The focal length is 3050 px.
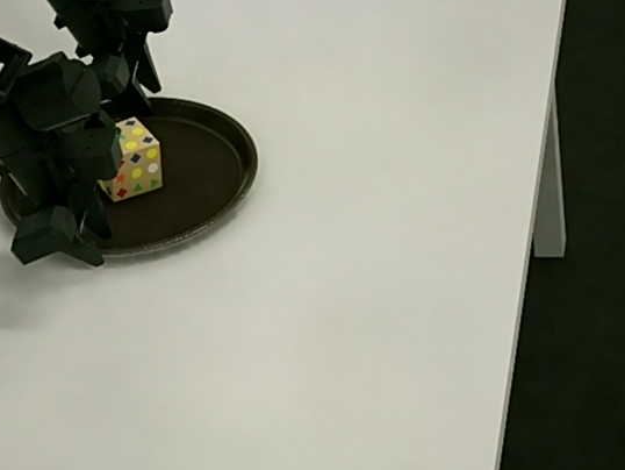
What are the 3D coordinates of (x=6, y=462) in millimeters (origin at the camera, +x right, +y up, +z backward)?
(-286, -212, -2841)

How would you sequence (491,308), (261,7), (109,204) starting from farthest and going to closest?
1. (261,7)
2. (109,204)
3. (491,308)

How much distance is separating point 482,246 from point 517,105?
241 mm

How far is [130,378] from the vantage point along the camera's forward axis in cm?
291.9

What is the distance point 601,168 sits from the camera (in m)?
4.368

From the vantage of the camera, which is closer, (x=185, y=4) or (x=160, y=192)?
(x=160, y=192)

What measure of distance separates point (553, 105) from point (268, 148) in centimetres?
95.2

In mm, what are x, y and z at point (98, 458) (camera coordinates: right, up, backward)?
(-199, -208, -2831)

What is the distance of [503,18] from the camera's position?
10.973ft

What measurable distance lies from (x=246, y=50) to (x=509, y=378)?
63.4 centimetres

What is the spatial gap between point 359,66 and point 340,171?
190mm

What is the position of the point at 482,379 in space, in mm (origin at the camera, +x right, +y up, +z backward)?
(160, -136, -2863)

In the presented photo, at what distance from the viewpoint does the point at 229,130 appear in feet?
10.528

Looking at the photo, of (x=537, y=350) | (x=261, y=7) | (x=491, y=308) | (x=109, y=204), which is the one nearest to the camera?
(x=491, y=308)

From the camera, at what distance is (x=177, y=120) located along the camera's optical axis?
325.0 cm

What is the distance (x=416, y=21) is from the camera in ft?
11.016

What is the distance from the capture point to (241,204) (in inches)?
122.98

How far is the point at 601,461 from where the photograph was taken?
3874 mm

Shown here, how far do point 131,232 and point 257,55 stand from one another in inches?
13.02

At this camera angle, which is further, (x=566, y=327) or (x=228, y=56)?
(x=566, y=327)

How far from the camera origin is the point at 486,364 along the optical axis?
9.449ft

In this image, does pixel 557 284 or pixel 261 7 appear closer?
pixel 261 7

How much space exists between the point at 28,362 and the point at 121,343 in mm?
92
